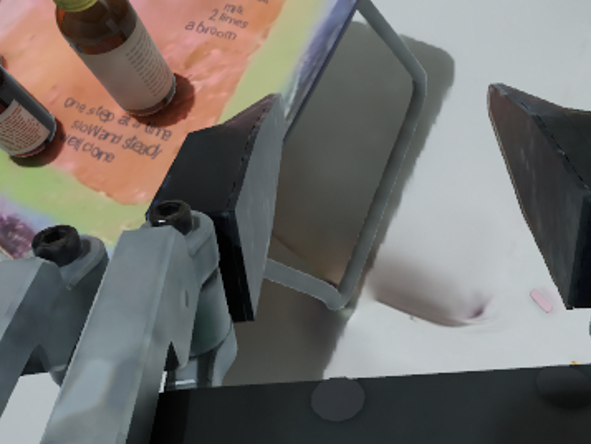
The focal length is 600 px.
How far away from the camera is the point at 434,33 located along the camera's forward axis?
781mm

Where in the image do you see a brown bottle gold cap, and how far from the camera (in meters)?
(110,58), 0.402 meters

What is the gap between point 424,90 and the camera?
28.34 inches

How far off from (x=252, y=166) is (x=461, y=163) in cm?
65.2

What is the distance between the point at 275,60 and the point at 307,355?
0.329 metres

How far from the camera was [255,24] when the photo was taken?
49.0cm

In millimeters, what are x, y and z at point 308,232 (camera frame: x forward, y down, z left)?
(707, 11, -17)

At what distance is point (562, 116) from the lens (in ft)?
0.319

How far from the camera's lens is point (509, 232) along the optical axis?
2.209 ft

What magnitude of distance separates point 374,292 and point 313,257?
0.265 feet

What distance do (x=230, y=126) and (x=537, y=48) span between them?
75.8 cm

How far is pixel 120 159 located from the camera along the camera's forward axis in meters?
0.465

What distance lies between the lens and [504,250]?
667mm

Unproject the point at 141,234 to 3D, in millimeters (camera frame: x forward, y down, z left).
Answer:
(65, 1, 16)

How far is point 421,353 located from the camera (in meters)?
0.642

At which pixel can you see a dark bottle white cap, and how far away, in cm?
[4, 95], 41.8 cm
